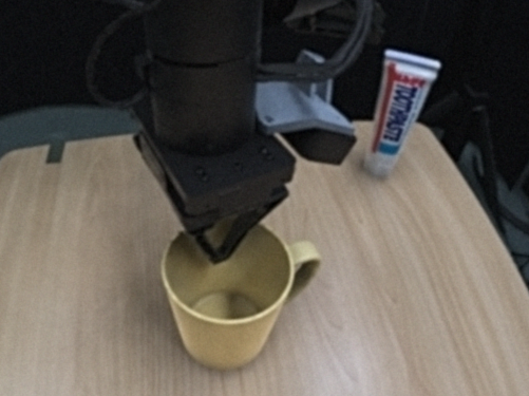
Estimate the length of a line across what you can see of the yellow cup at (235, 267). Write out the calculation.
Actual size ≈ 10.4 cm
Edges: (182, 339), (266, 226)
Size in pixels = sqrt((266 - 182)^2 + (339 - 226)^2) = 141 px
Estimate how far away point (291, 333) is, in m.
0.354
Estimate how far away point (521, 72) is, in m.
1.088
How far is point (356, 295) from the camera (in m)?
0.374
